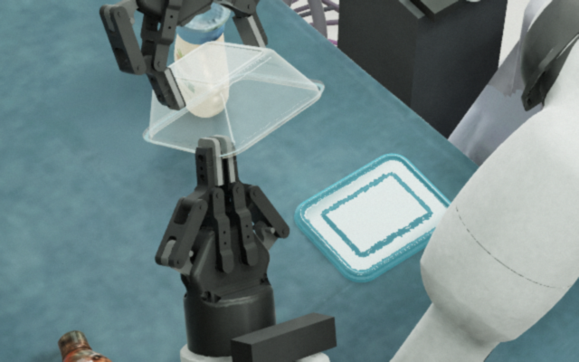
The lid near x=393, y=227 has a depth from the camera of 6.6ft.
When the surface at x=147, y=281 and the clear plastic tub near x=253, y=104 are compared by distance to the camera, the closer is the clear plastic tub near x=253, y=104.
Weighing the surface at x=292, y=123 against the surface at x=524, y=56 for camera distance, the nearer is the surface at x=524, y=56.
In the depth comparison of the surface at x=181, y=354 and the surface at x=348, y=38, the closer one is the surface at x=181, y=354.
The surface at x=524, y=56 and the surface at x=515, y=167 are 0.4ft apart.
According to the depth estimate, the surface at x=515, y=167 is 4.7ft from the camera.
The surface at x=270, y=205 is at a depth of 5.3ft.
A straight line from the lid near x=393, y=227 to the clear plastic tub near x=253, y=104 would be 1.5ft long.
